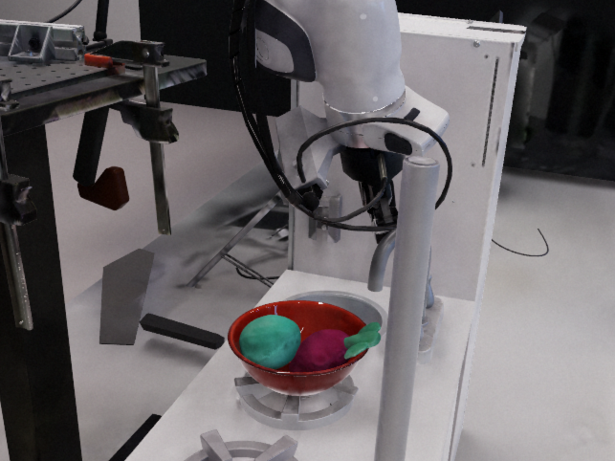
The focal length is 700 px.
Tell me the distance from the viewpoint to the point at (162, 365). Measure in centimetres. 162.3 cm or so.
how far away is the toy tap spout located at (374, 278) from the camera in this shot
Measure in centimetres. Around 85.5 cm.
Give me the range from the camera to the point at (351, 85). Measure in centimetres. It's roughly 68.8 cm from the lens.
Where along the depth axis is the point at (5, 131), counting from the camera (centimetres)? I'd say 69.4 cm.
How far is the point at (406, 130) from where the picture was taken (centimetres)? Somewhere near 70.3 cm.
Quick one: depth of the point at (174, 323) (centimetres)? 165.9 cm from the camera.
